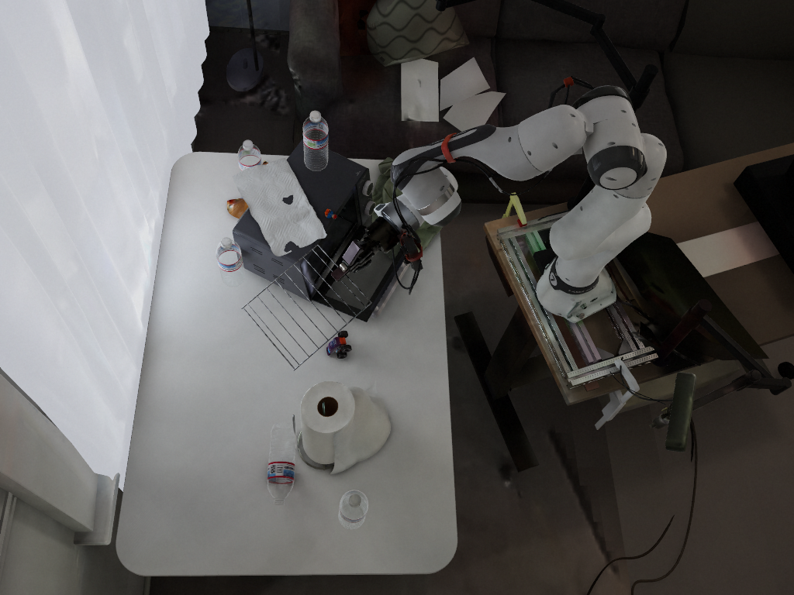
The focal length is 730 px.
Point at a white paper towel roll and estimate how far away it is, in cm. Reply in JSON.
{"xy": [365, 411], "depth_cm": 165.2}
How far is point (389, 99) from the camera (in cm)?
277.7
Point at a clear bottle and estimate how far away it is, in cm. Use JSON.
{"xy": [277, 468], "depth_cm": 172.4}
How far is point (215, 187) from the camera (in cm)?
213.9
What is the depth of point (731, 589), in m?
2.487
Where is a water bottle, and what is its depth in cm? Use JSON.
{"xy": [315, 162], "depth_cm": 191.3}
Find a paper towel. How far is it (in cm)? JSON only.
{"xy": [295, 221], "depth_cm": 187.2}
